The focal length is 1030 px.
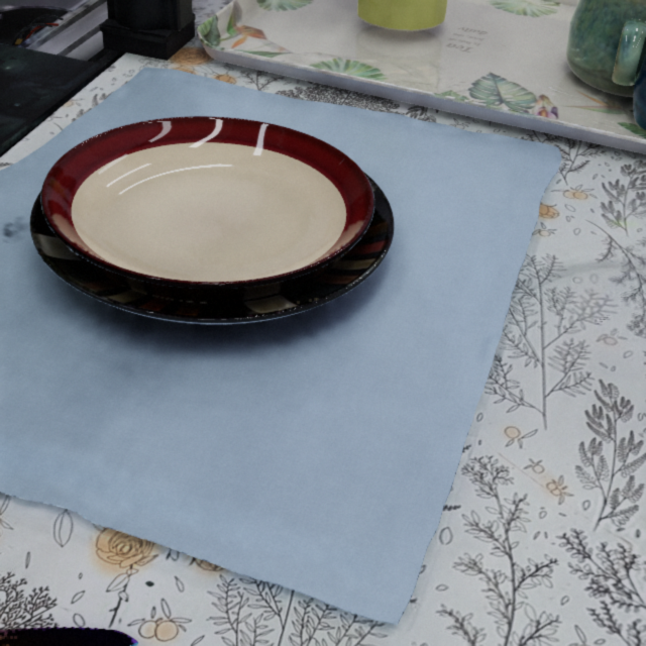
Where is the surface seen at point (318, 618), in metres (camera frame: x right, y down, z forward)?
(-0.002, 0.128, 0.444)

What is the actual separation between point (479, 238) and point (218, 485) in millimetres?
279

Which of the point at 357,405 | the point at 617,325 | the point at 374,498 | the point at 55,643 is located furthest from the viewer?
the point at 617,325

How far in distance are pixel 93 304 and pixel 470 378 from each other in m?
0.226

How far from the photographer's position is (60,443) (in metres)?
0.517

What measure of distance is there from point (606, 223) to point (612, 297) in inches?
3.52

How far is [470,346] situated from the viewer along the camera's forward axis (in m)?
0.594

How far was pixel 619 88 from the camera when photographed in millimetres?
852

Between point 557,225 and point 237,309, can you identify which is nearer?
point 237,309

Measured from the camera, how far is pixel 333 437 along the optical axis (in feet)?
1.742

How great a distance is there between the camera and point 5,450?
0.510m

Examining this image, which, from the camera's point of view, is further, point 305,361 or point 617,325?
point 617,325

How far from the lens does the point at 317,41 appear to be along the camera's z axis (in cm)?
93.3

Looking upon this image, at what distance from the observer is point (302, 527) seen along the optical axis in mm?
481

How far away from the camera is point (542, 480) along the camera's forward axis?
1.692 feet

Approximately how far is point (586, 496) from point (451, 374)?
0.104 meters

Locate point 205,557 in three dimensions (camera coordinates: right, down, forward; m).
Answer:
(-0.053, 0.105, 0.461)

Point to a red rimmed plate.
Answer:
(112, 195)
